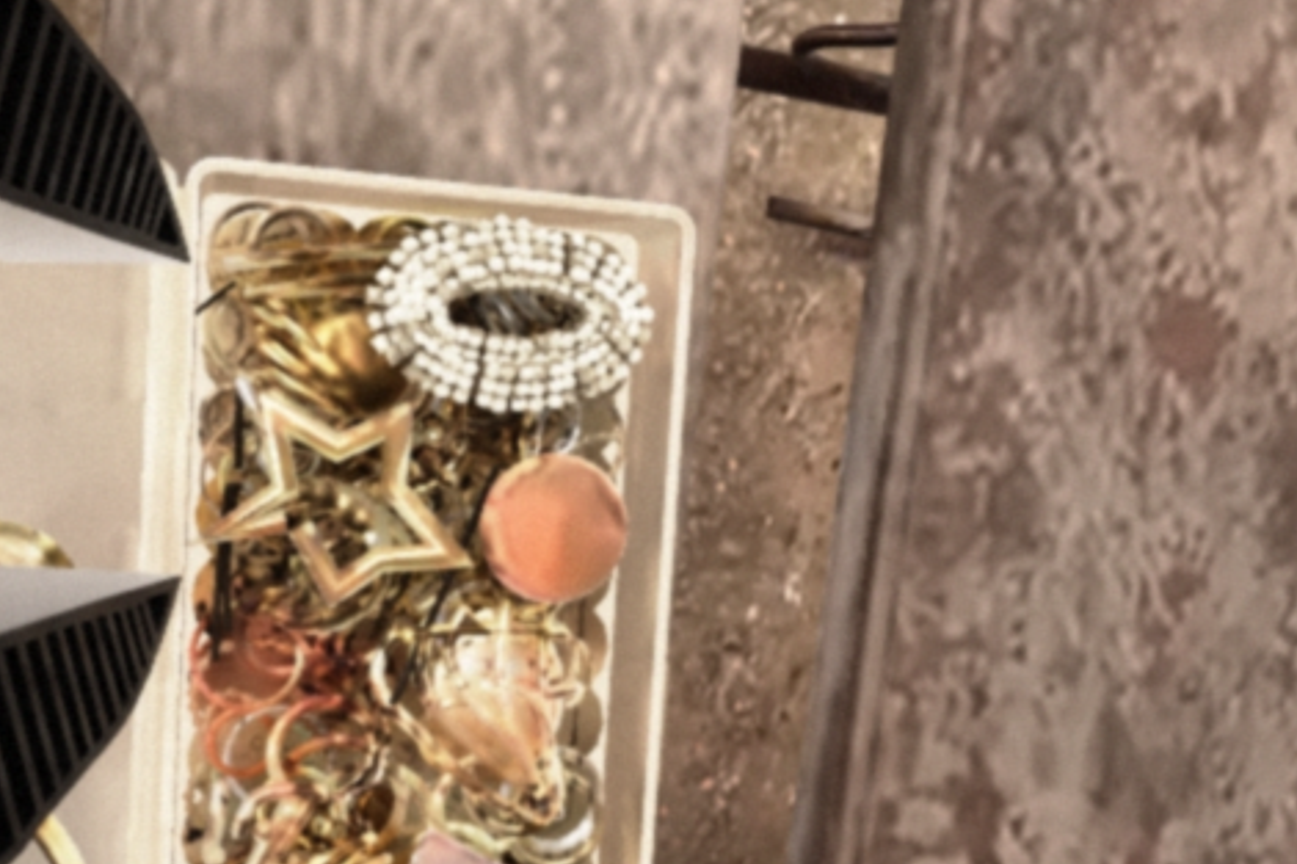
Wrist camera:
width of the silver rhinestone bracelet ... 3 centimeters.
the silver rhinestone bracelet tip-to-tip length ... 4 centimeters.
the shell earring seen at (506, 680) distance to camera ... 23 centimeters.
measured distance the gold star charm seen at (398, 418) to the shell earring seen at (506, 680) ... 4 centimeters.
